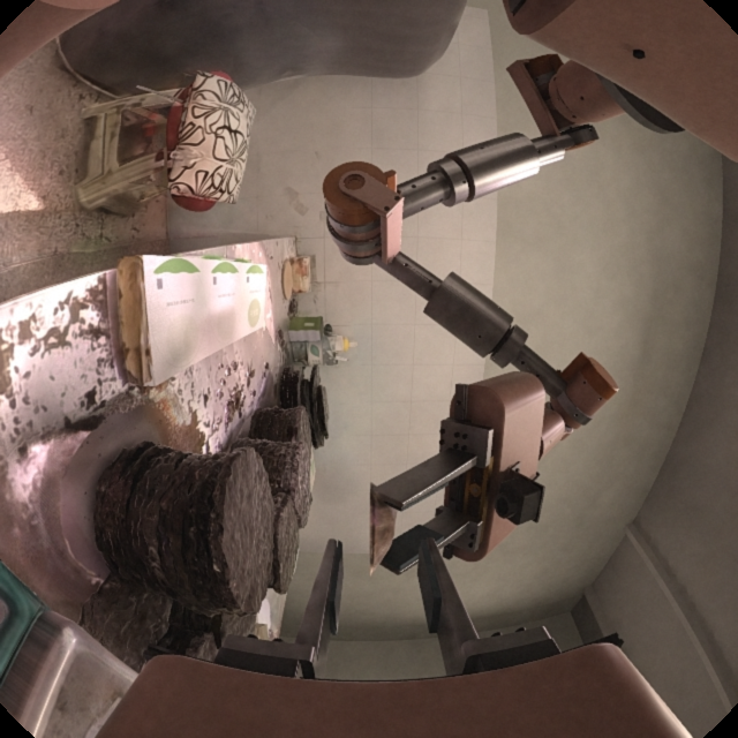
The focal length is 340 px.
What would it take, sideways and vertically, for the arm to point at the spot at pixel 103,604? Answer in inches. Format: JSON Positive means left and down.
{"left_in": 12.0, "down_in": 7.1}
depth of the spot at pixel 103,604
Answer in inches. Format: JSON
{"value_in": 9.3}
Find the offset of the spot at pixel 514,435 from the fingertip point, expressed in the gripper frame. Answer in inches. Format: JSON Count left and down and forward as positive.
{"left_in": -3.8, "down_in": -1.5, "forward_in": 3.2}
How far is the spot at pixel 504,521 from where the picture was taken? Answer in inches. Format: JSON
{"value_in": 9.3}
